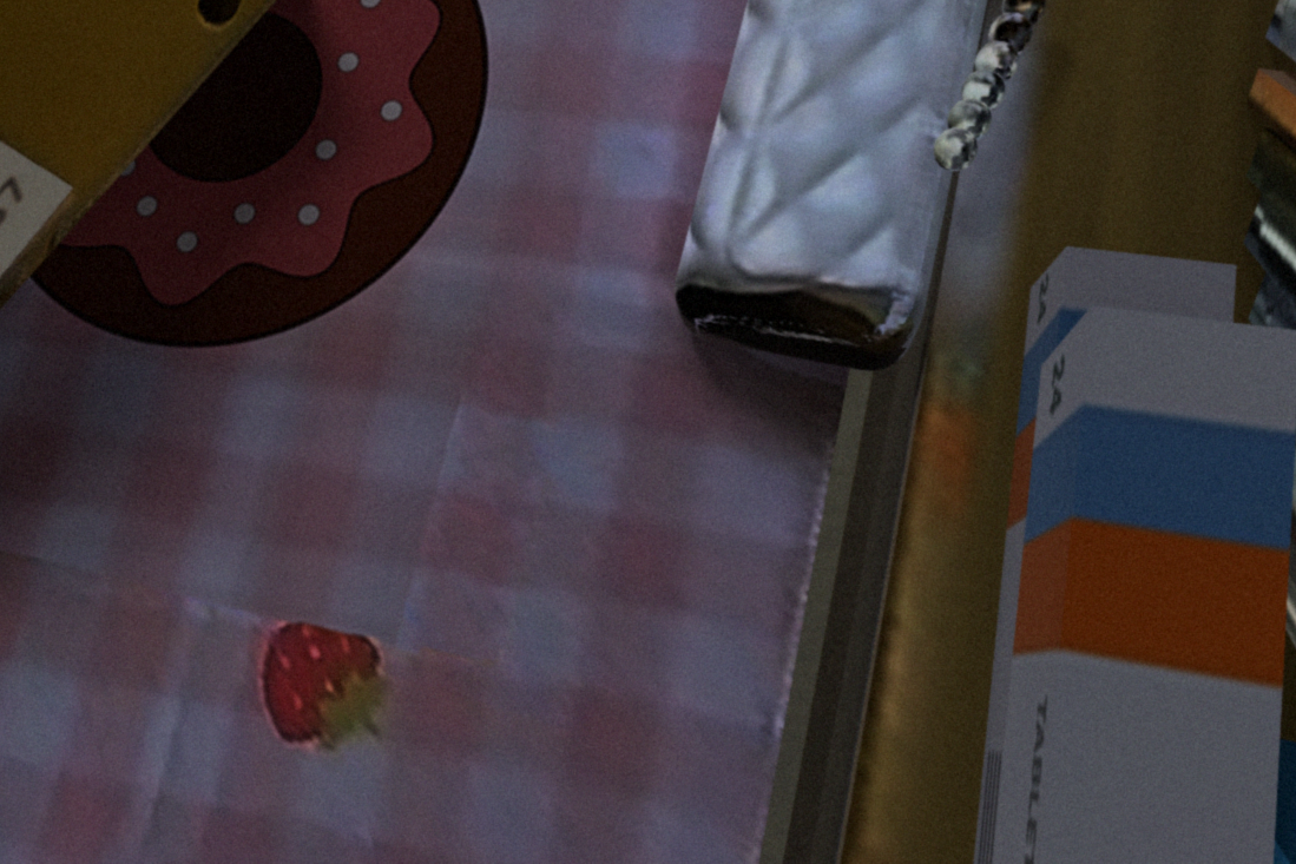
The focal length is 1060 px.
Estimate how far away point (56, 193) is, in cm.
35.6
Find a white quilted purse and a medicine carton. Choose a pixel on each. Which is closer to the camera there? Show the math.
White quilted purse: at (809, 218), depth ≈ 28.7 cm
Medicine carton: at (1189, 508), depth ≈ 18.7 cm
Compare the depths: 18.7 < 28.7
Closer to the camera: medicine carton
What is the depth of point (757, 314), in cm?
28.9
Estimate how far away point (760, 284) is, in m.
0.287
